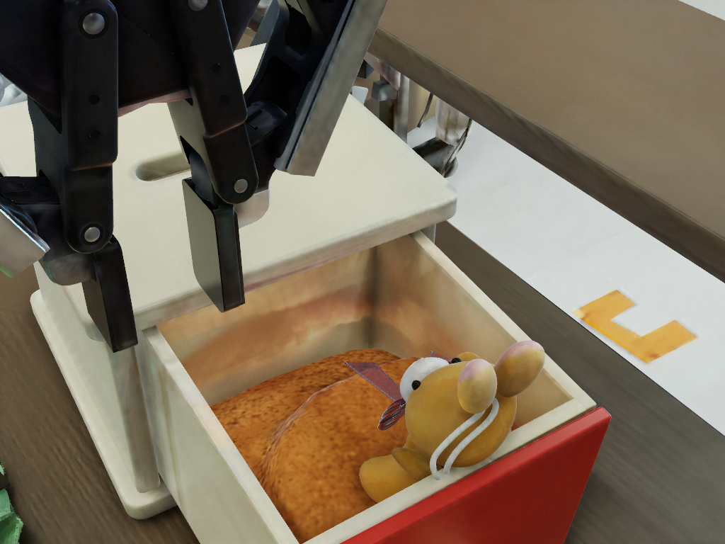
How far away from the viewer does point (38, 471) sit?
39.9 centimeters
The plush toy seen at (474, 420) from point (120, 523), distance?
17.4 centimeters
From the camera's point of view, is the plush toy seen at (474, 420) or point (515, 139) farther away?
point (515, 139)
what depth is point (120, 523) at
37.9 centimeters
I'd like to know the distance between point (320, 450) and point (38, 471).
14.2 centimeters
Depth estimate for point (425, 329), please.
38.1 centimeters
